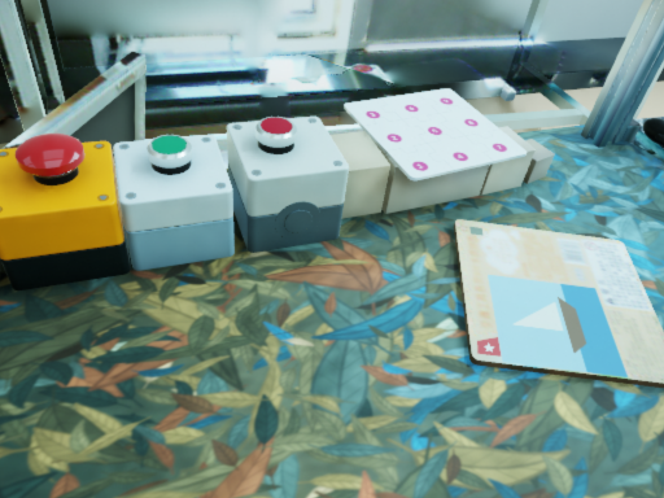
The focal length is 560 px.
Straight-line distance, the orange red button box located at x=56, y=208 to the grey green button box located at x=196, y=200: 8.3 cm.
Comparing how far the white numbered puzzle board located at x=428, y=131 and the spot at pixel x=448, y=323 are from the camera, the nearer is the spot at pixel x=448, y=323.
The grey red button box located at x=300, y=195 sits 39.9 cm from the camera.
The range from the camera to the orange red button box located at x=56, y=208 is 34.4 cm.
Looking through the camera, the grey green button box located at x=196, y=200 is about 37.2 cm away.
Seen from the camera, the sailboat puzzle board located at x=590, y=292 lies at a depth of 42.0 cm.
